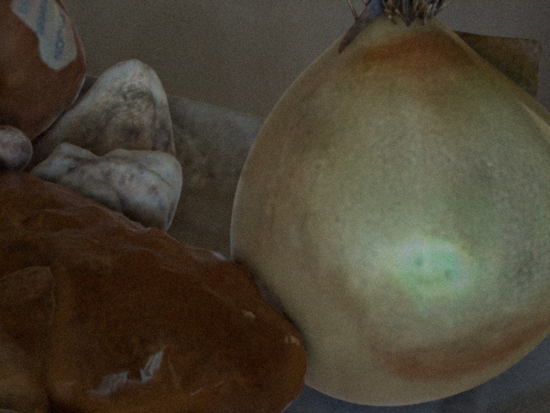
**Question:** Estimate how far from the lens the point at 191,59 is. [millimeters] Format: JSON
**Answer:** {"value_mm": 848}

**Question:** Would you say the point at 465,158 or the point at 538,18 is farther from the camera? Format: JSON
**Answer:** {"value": "point at 538,18"}

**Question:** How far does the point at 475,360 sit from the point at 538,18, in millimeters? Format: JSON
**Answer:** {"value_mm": 974}

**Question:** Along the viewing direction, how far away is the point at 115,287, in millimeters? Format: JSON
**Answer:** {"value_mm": 389}

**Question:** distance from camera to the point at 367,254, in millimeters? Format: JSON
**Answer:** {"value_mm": 396}

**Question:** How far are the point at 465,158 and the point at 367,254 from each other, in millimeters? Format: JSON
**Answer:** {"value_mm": 31}

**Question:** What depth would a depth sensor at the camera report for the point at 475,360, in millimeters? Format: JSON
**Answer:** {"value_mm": 412}

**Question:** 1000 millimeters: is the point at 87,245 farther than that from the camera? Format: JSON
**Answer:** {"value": false}

